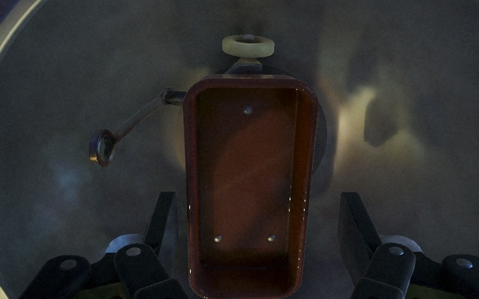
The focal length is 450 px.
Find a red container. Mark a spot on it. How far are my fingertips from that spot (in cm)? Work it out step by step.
Where the fingertips would meet: pixel (258, 206), depth ≈ 19.0 cm
Red container: pixel (260, 194), depth ≈ 19.8 cm
Ahead = object depth − fingertip depth = 19.8 − 19.0 = 0.8 cm
Right of the fingertips ≈ 0.2 cm
Down from the fingertips ≈ -0.4 cm
Straight-line distance = √(ahead² + right² + down²) = √(0.8² + 0.2² + (-0.4)²) = 0.9 cm
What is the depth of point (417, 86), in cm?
18.1
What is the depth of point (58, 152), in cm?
18.3
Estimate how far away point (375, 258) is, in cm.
13.5
